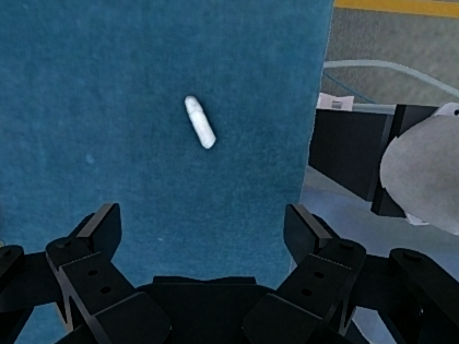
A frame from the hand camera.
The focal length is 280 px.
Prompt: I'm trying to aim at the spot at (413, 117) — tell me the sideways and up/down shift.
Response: 0.304 metres to the right, 0.028 metres up.

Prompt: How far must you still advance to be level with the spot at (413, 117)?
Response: Around 0.274 metres.

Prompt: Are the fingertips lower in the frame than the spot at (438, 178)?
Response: Yes.

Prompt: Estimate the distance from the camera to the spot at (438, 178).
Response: Around 0.337 metres.

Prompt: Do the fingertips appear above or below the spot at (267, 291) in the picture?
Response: Above.

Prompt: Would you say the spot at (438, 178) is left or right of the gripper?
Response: Right.

